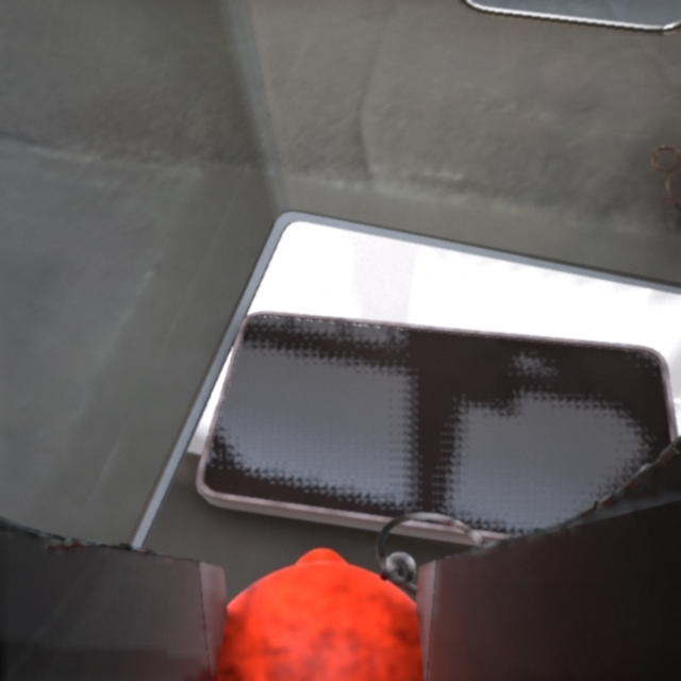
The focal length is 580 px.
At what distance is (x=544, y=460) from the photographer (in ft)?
0.547

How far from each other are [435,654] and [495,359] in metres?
0.117

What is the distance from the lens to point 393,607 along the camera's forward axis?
3.79 inches

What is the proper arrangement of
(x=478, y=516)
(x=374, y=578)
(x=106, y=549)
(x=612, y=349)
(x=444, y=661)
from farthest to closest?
(x=612, y=349) → (x=478, y=516) → (x=374, y=578) → (x=444, y=661) → (x=106, y=549)

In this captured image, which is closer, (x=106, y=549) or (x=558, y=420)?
(x=106, y=549)

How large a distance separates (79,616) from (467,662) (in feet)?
0.136

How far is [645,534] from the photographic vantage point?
3.0 centimetres

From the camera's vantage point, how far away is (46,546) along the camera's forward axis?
41 mm

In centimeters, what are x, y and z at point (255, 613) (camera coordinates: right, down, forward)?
(-1.4, 4.5, 9.5)

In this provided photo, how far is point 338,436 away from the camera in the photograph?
0.575 ft

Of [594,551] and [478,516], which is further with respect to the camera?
[478,516]

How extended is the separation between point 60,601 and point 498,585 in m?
0.037

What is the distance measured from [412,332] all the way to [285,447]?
0.056 meters

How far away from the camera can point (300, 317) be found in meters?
0.198

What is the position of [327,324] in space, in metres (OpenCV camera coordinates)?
(-0.005, -0.006, 0.196)

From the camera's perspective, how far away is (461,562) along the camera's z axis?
66mm

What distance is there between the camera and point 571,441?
0.554 ft
